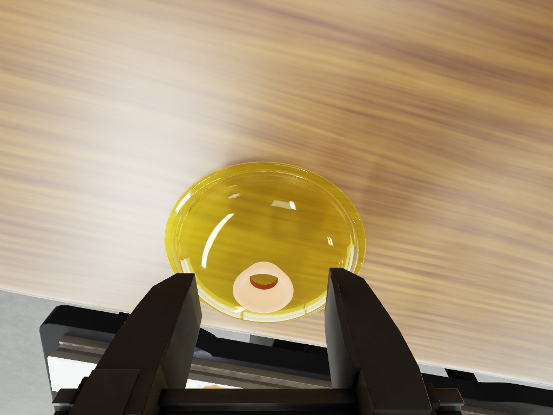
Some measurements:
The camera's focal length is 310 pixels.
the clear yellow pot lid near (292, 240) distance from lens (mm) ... 118
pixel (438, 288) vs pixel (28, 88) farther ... pixel (438, 288)
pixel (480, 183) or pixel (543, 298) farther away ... pixel (543, 298)
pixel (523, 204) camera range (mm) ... 128
